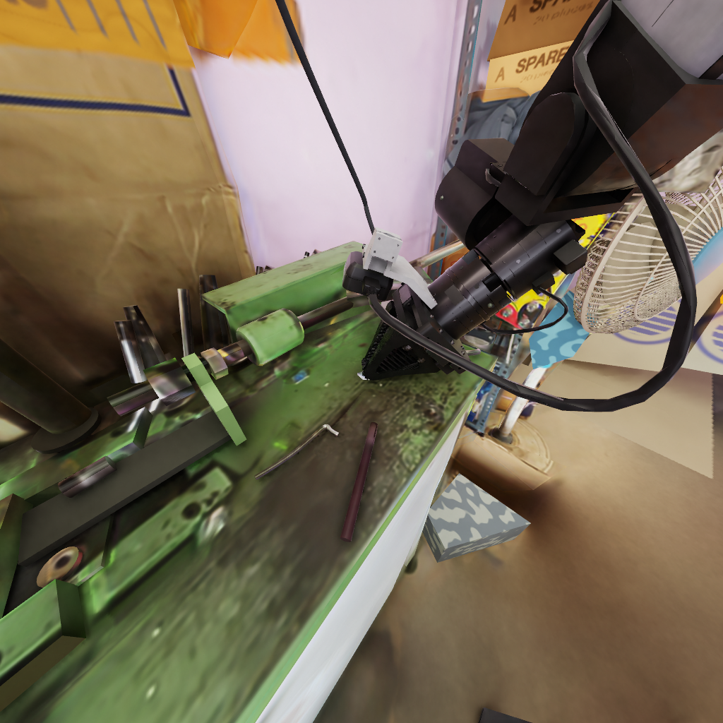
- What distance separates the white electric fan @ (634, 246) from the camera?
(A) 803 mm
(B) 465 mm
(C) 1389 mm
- B
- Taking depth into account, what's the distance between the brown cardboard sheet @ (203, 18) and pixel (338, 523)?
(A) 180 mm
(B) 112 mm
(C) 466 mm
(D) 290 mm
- C
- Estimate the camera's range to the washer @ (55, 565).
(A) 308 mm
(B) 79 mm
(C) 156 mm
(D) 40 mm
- C
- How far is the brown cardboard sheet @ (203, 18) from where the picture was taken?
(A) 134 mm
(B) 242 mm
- B
